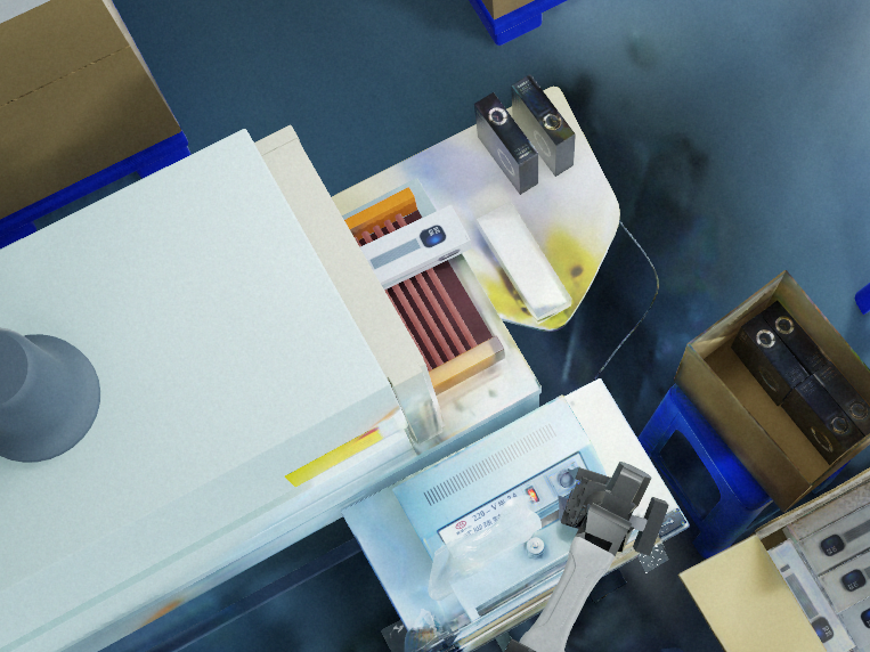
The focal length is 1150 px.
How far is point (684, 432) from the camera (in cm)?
235.2
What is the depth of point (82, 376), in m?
1.587
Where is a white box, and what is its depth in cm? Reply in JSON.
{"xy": [546, 296], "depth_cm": 218.7}
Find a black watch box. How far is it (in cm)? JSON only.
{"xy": [840, 396], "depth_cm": 215.8}
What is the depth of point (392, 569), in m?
2.012
